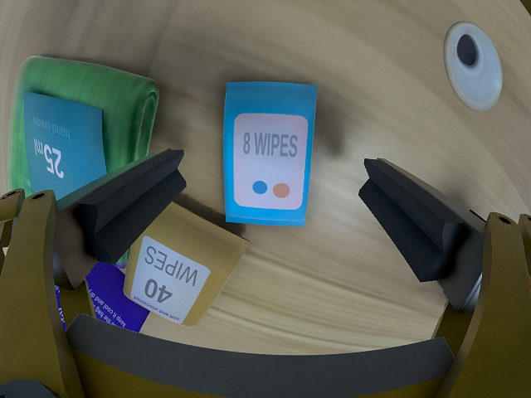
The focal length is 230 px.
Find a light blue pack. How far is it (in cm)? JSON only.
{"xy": [279, 132], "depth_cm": 12.5}
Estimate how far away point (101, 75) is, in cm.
10.8
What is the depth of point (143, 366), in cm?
1.7
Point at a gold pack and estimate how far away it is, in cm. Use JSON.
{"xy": [179, 250], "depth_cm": 14.9}
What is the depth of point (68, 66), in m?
0.105
